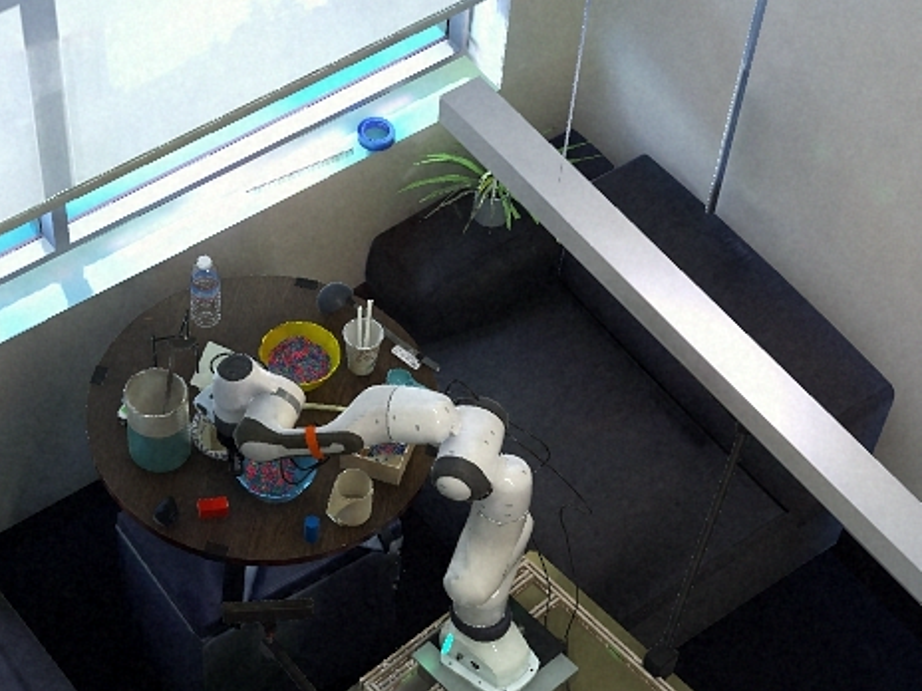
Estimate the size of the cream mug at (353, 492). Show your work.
Physical span ≈ 11.5 cm
Endpoints: (344, 523), (360, 470)
Span in pixels = √((360 - 344)² + (523 - 470)²) = 55 px
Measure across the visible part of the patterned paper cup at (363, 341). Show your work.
Physical span ≈ 12.5 cm
Endpoints: (363, 318), (363, 374)
Span in pixels = 374 - 318 = 56 px
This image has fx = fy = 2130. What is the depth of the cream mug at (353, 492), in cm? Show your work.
Depth = focal length · physical span / span in pixels = 2130 · 11.5 / 55 = 445.4 cm
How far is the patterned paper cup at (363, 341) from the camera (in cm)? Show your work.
Depth = focal length · physical span / span in pixels = 2130 · 12.5 / 56 = 475.4 cm
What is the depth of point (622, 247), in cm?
314.9
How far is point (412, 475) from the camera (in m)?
4.530
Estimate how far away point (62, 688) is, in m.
4.935
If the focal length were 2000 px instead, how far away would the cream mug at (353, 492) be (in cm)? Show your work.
Depth = focal length · physical span / span in pixels = 2000 · 11.5 / 55 = 418.2 cm
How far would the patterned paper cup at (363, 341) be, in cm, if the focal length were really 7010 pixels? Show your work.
Depth = focal length · physical span / span in pixels = 7010 · 12.5 / 56 = 1564.7 cm
